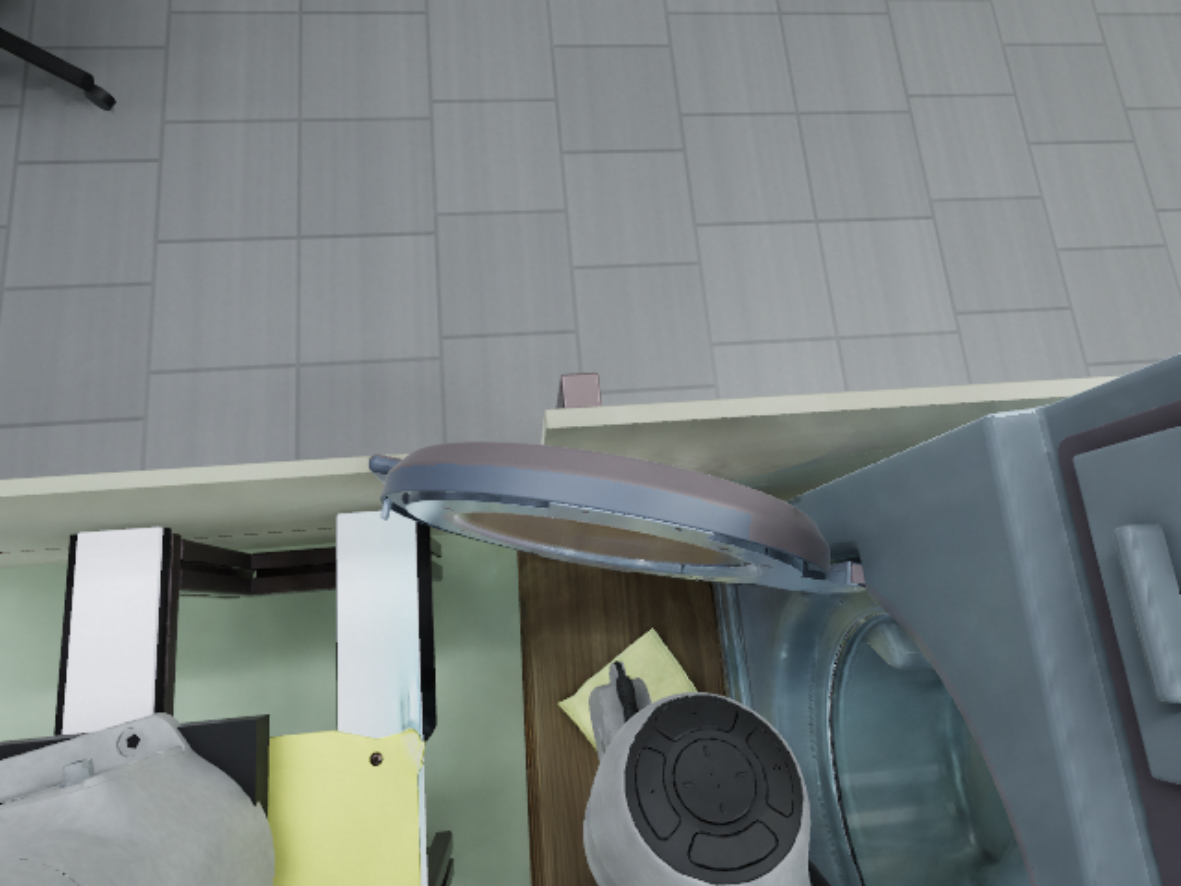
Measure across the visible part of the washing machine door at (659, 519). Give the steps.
Actual size: about 23.6 cm
Endpoints: (371, 471), (830, 548)
Apparent size = sqrt((830 - 371)^2 + (548 - 471)^2) = 465 px
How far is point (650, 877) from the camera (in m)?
0.264
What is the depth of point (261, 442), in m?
1.469
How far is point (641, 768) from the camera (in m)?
0.273
